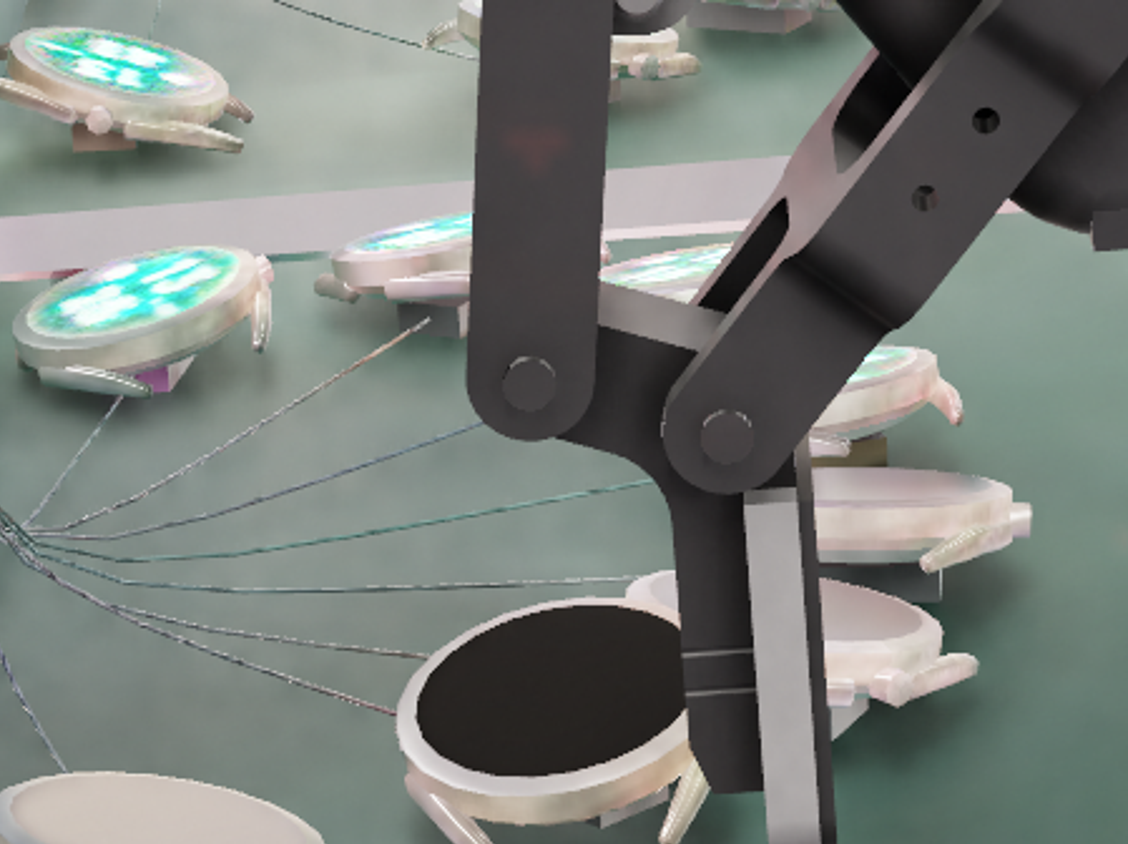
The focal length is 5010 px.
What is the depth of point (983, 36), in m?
0.448
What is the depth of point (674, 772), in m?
0.676
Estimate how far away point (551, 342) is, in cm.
46.6
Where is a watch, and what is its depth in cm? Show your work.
Position in the image: (202, 280)
Edges: (17, 367), (268, 283)
Span in the image = sqrt((268 - 17)^2 + (367 - 283)^2) = 265 px
Real span ≈ 4.8 cm
Depth = focal length * real span / span in the image = 5010 * 4.8 / 265 = 90.7 cm
